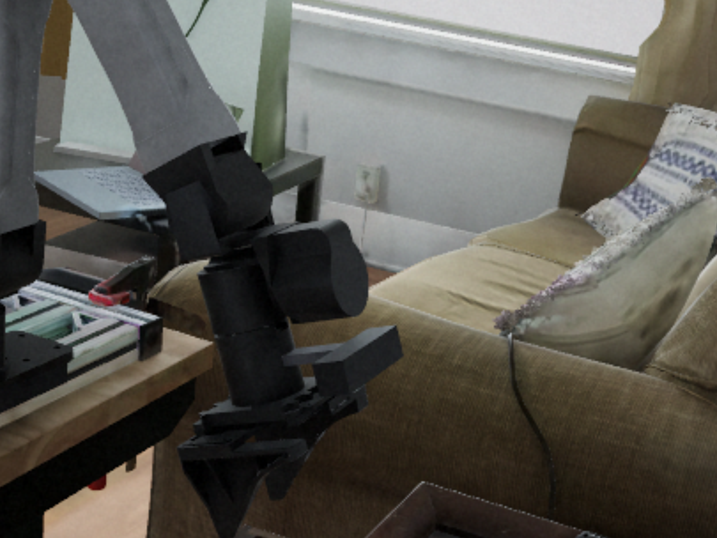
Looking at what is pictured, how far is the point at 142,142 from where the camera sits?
3.022 ft

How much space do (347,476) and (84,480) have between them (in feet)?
1.246

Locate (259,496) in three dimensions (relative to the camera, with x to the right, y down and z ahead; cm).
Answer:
(-12.5, 28.8, 159.0)

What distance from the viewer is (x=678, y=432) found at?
1.321m

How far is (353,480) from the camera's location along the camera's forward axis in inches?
59.19

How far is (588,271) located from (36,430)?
0.740m

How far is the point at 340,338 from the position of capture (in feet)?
4.805

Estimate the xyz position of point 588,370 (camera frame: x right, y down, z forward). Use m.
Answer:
(0.263, 0.116, 1.412)

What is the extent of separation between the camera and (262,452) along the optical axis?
90.3 centimetres

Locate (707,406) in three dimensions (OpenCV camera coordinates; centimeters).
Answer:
(38.6, 15.1, 135.3)

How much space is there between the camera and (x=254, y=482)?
36.34 inches

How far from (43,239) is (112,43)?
21.3 centimetres

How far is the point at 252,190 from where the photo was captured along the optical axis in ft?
3.063

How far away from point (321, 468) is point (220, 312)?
0.620 m

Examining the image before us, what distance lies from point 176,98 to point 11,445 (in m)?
0.376

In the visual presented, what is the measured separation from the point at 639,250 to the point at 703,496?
39.3cm

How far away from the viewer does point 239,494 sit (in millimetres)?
946

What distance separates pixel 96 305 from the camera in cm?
133.5
